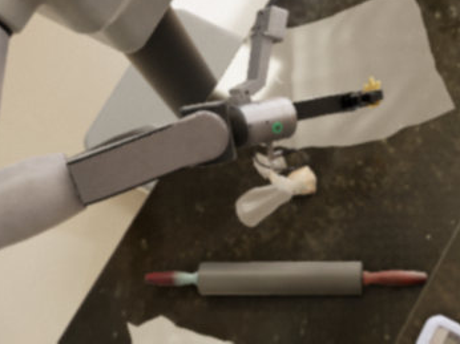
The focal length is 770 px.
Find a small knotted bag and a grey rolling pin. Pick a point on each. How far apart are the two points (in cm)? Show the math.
Small knotted bag: at (279, 194), depth ≈ 125.3 cm
Grey rolling pin: at (334, 272), depth ≈ 117.0 cm
Gap across the image ≈ 14.2 cm
Depth gap = 125.3 - 117.0 = 8.3 cm
Total distance = √(gap across the image² + depth gap²) = √(14.2² + 8.3²) = 16.4 cm
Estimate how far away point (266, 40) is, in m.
0.991
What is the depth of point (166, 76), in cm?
155.0
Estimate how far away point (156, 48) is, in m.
1.436
